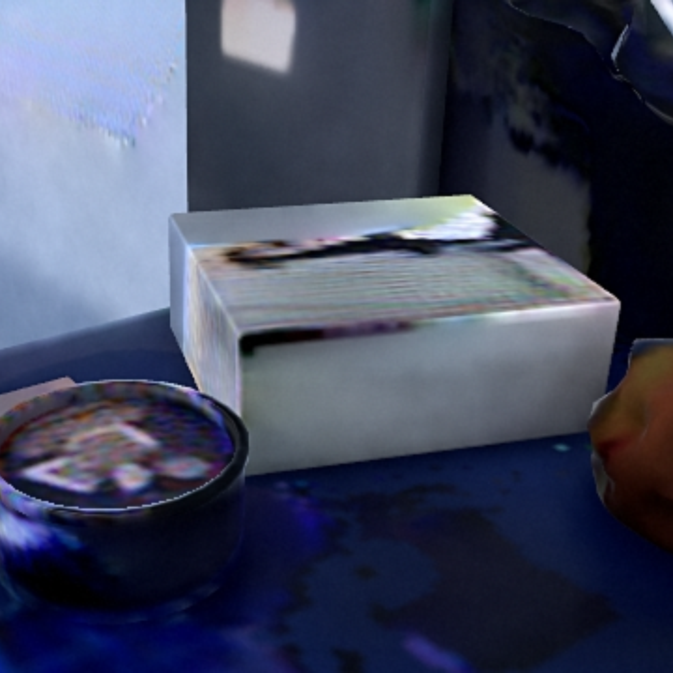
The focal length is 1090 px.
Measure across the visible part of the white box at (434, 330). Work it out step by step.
Actual size ≈ 14.3 cm
Edges: (179, 346), (618, 319)
Size in pixels = √((618 - 179)² + (346 - 319)²) = 440 px
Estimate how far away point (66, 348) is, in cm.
40.0
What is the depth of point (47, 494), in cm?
26.2
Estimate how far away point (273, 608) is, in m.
0.269
